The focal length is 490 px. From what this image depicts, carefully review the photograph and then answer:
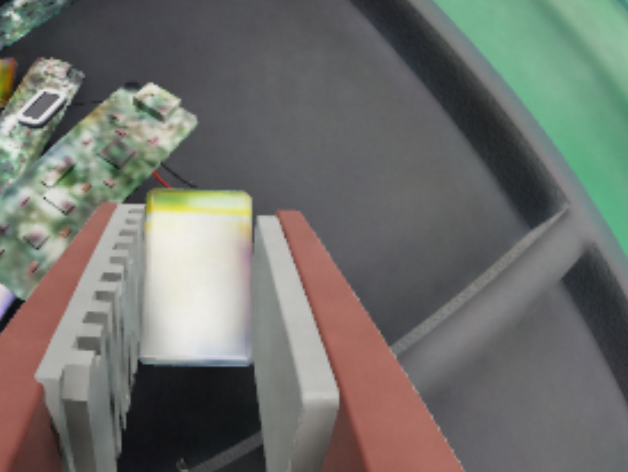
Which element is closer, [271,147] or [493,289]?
[493,289]

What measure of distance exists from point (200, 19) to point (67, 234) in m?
0.123

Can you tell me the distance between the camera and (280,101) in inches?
6.31

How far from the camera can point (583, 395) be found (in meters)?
0.154

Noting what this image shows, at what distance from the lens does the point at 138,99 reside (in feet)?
0.287

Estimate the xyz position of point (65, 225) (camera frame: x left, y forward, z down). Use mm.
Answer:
(40, 72, -1)

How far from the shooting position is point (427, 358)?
11.8 centimetres

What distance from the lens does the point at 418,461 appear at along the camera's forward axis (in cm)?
3.1

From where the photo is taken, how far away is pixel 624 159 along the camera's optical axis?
281mm

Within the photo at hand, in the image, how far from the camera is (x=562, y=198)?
15.3 cm

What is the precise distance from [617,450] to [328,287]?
0.555 feet

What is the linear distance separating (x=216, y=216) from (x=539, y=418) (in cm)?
13.1

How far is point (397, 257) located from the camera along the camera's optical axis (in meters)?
0.151

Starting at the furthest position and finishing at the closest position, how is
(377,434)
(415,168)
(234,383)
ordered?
(415,168) → (234,383) → (377,434)

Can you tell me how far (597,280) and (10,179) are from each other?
19.2cm

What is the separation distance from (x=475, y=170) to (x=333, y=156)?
55 millimetres

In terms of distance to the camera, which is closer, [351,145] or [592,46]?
[351,145]

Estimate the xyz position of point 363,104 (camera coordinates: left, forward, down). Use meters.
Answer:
(-0.018, 0.170, -0.046)

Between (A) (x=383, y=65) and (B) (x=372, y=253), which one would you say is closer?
(B) (x=372, y=253)

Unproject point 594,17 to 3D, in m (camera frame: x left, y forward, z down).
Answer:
(-0.245, 0.342, -0.172)

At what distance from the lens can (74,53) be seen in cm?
14.6

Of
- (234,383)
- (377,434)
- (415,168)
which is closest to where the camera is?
(377,434)

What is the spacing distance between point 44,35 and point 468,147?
0.525 ft
